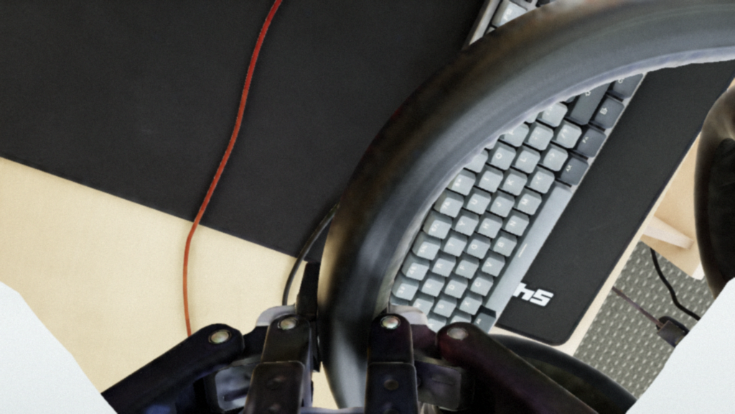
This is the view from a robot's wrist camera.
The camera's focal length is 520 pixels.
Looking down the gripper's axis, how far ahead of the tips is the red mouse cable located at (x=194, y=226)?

Roughly 200 mm

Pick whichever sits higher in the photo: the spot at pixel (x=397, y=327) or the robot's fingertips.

The robot's fingertips

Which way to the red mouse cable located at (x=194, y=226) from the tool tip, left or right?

Left

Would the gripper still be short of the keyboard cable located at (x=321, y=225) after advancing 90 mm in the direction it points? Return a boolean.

True

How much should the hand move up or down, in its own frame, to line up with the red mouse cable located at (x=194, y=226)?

Down by 66 mm

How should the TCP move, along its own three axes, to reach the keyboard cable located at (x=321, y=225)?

Left by 29 mm, down by 67 mm, forward by 206 mm

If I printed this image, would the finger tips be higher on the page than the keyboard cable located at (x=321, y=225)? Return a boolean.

False

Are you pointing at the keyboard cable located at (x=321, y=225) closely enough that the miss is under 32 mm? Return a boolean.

False

